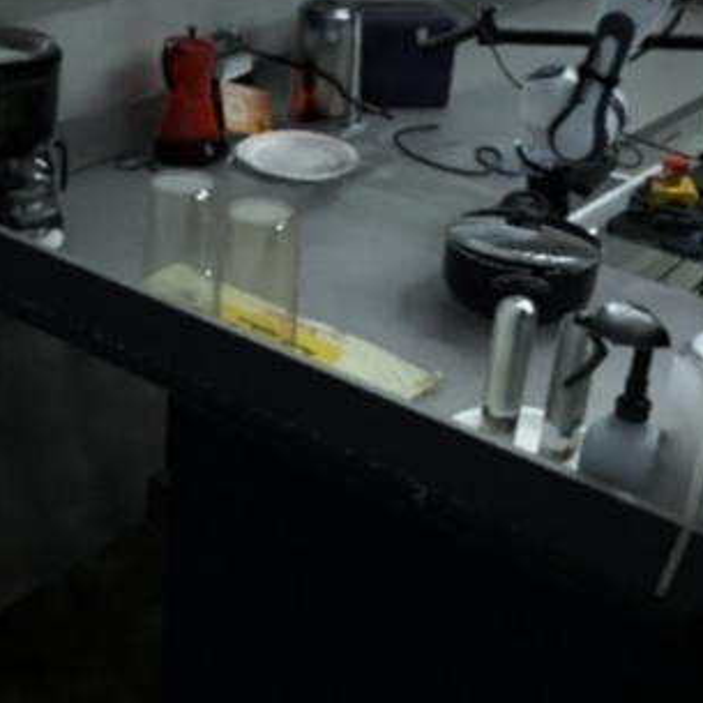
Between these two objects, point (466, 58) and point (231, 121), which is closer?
point (231, 121)

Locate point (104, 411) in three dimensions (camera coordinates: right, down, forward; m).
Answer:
(-0.514, 0.125, 3.032)

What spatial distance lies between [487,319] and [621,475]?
1.956ft

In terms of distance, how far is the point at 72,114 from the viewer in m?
2.640

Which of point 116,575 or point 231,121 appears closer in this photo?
point 231,121

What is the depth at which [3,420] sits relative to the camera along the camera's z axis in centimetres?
277.0

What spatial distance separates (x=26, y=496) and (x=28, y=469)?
6.4 cm

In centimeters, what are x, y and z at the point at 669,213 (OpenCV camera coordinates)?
(54.6, -23.8, 259.4)

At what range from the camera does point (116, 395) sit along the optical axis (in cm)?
304.6

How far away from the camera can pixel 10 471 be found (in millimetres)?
2840

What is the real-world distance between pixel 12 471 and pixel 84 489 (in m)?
0.249

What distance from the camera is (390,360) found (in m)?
2.144

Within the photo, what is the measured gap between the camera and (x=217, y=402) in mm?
2033

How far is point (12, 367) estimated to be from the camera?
2.740 meters

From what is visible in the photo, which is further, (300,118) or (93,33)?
(300,118)

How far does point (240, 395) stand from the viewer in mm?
2002

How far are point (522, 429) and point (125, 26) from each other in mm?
1167
